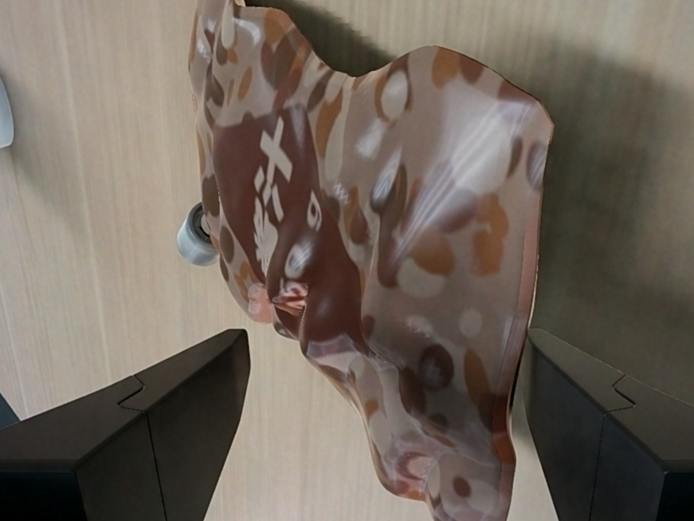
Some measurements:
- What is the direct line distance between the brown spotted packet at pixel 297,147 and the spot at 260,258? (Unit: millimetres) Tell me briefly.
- About 42 millimeters, straight-line.
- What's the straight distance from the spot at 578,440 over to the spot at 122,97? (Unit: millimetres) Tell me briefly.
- ~278 millimeters
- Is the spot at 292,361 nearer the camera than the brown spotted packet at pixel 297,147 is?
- No
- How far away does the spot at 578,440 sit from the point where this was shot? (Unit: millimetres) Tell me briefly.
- Roughly 133 millimeters.
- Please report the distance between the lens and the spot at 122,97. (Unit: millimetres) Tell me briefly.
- 357 millimeters, roughly.
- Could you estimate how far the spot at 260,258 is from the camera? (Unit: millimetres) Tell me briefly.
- Roughly 239 millimeters from the viewpoint.
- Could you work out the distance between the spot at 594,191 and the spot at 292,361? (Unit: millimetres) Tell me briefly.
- Straight line: 164 millimeters.
